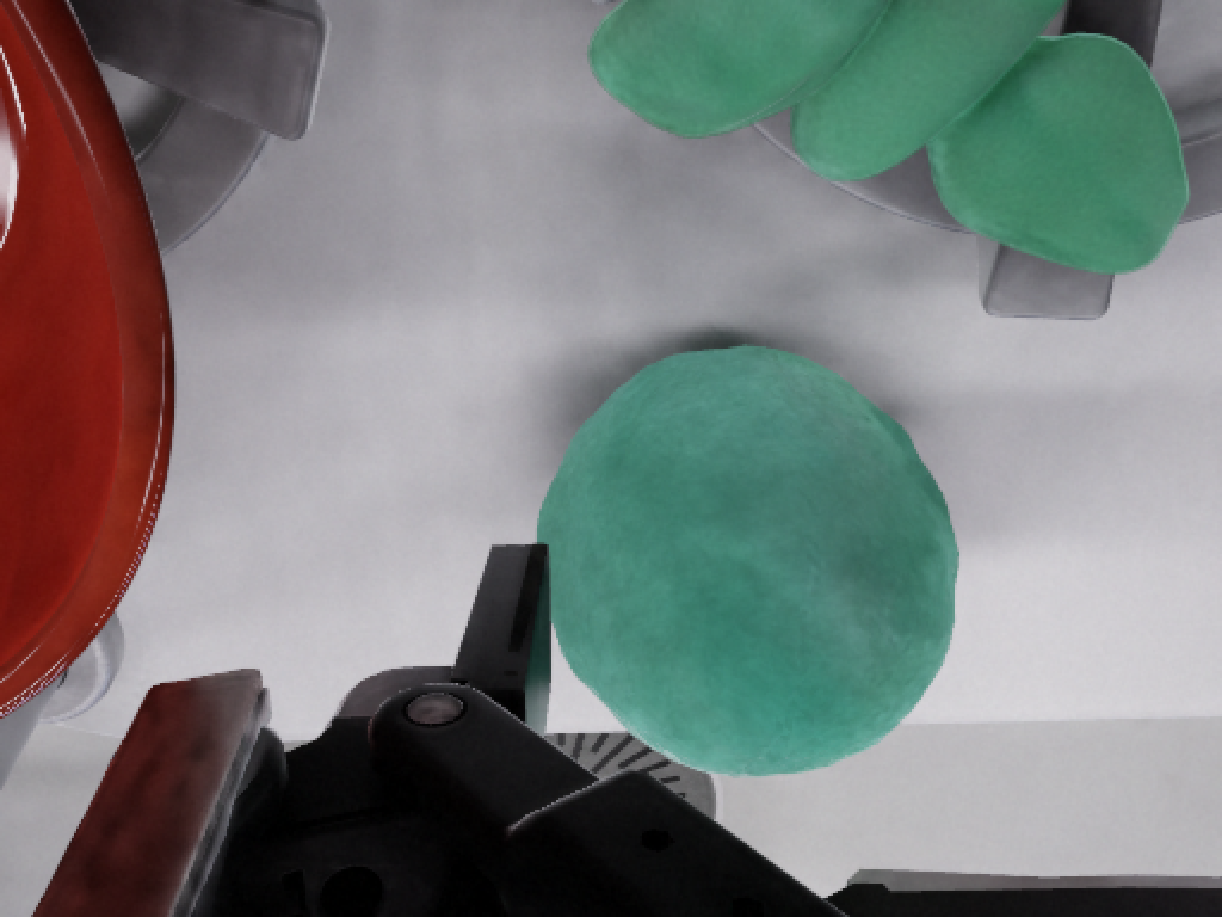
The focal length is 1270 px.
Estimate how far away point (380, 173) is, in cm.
20.1
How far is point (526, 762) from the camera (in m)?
0.105
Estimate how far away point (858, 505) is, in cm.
17.8
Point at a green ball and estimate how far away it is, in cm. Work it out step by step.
Position in the image: (717, 576)
Edges: (596, 410), (904, 718)
Span in the image = sqrt((904 - 596)^2 + (718 - 410)^2) = 436 px
Real span ≈ 6.4 cm
Distance = focal length * real span / span in the image = 1270 * 6.4 / 436 = 18.6 cm
